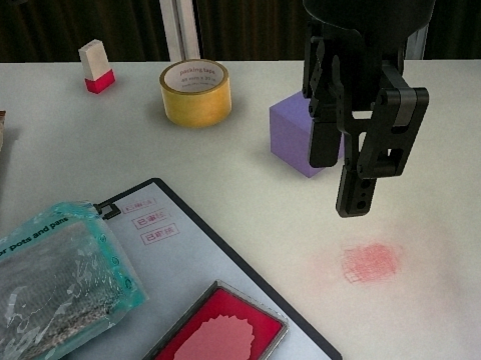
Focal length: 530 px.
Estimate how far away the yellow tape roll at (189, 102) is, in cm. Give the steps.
Actual size ≈ 8.3 cm
Opposite edges: (163, 97), (229, 88)
Size in pixels = √((229 − 163)² + (97 − 88)²) = 67 px
Distance = focal length × actual size ÷ size in pixels = 530 × 8.3 ÷ 67 = 65.7 cm
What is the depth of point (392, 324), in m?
0.471
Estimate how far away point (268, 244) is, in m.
0.535
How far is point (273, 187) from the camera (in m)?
0.597
